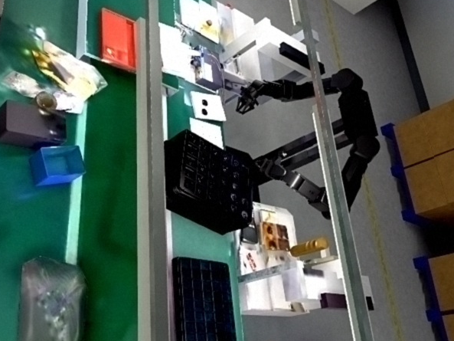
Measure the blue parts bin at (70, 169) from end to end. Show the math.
Actual size ~ 21.2 cm
Opposite edges: (30, 167), (83, 161)
Apparent size = sqrt((83 - 30)**2 + (167 - 161)**2) = 53 px
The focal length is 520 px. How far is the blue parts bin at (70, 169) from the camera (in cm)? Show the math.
Distance = focal length * actual size / apparent size = 520 * 21.2 / 53 = 208.0 cm
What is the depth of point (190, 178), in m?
2.400
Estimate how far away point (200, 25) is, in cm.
323.9
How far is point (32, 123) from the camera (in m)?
2.065
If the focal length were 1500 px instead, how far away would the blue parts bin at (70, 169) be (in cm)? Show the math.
Distance = focal length * actual size / apparent size = 1500 * 21.2 / 53 = 600.0 cm
